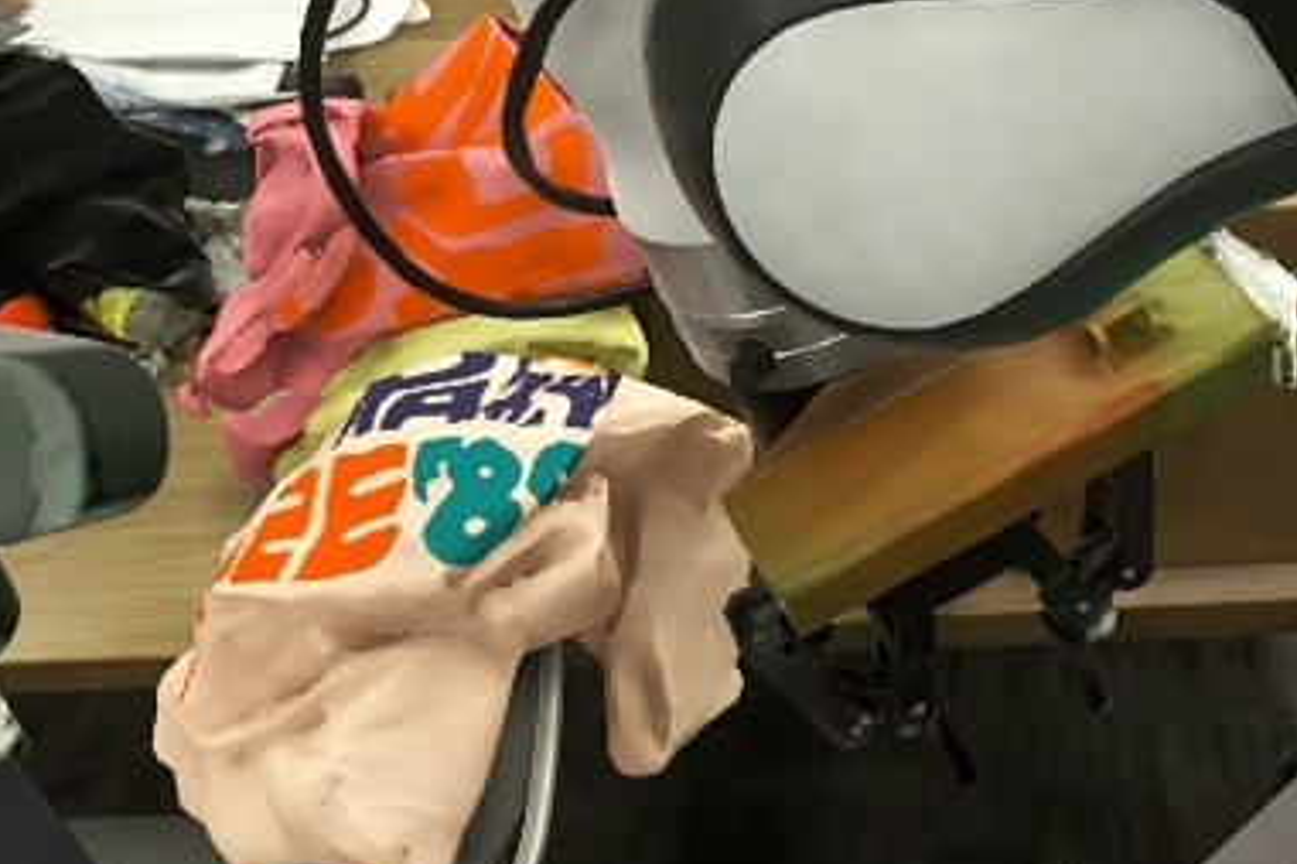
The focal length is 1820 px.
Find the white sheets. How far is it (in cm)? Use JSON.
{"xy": [244, 22], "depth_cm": 155.6}
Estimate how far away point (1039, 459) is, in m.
0.425
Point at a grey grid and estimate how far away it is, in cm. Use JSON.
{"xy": [5, 25], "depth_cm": 143.4}
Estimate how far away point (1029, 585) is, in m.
1.117
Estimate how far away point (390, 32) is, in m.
1.609
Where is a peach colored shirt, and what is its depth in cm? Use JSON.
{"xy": [411, 568], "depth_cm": 60.7}
